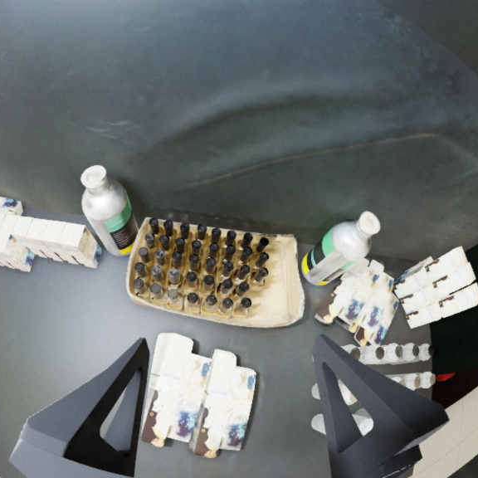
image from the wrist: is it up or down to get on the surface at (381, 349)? down
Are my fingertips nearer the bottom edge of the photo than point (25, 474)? no
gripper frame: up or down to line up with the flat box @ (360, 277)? down
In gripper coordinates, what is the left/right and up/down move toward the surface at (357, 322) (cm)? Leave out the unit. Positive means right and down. (25.5, 21.5)
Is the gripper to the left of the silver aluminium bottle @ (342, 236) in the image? yes
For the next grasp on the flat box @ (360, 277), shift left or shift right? right
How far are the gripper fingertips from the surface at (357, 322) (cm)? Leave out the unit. 39.4
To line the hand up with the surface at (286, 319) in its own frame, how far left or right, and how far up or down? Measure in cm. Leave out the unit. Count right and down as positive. (11.0, 19.8)
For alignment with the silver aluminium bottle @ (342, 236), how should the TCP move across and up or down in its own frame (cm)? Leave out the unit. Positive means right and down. (17.1, 3.7)
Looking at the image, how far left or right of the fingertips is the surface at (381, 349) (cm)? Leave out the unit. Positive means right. 23.5
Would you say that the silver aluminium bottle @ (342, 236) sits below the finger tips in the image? no
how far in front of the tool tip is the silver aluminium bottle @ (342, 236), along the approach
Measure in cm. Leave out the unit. 21.2
